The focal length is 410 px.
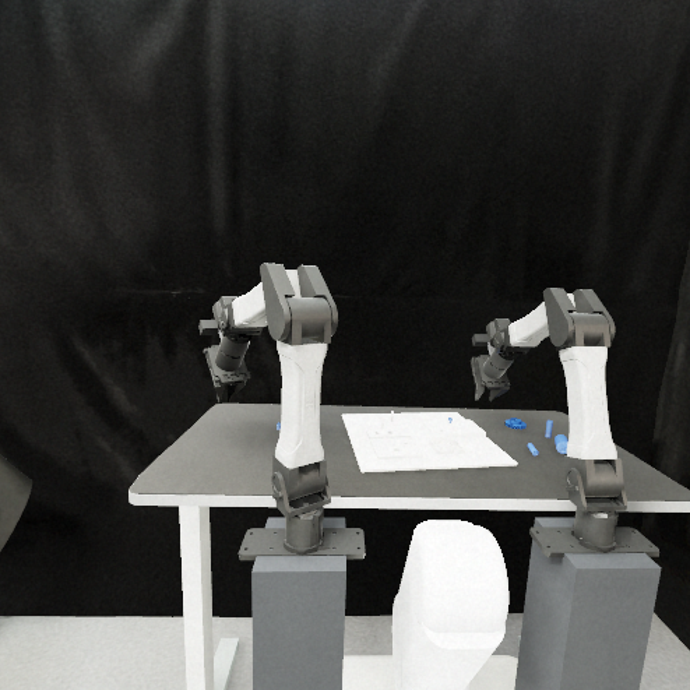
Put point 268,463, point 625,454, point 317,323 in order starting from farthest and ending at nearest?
point 625,454 → point 268,463 → point 317,323

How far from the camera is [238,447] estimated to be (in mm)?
1047

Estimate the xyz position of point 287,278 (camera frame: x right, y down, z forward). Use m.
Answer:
(-0.085, -0.097, 0.627)

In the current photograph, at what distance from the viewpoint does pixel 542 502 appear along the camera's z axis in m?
0.817

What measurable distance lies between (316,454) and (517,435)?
2.480 feet

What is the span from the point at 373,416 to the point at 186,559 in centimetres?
64.0

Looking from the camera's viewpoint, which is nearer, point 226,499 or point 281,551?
point 281,551

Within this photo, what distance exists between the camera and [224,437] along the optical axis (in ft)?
3.635

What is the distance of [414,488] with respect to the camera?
33.69 inches

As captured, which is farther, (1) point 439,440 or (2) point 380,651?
(2) point 380,651

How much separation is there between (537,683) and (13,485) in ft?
5.869

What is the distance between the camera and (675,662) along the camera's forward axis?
4.749 feet

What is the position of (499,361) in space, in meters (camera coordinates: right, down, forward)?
(0.400, 0.046, 1.033)

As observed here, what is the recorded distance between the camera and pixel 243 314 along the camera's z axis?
2.530 feet

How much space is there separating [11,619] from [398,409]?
173.3cm

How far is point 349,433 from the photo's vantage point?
3.728ft

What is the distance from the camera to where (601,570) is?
61.8cm
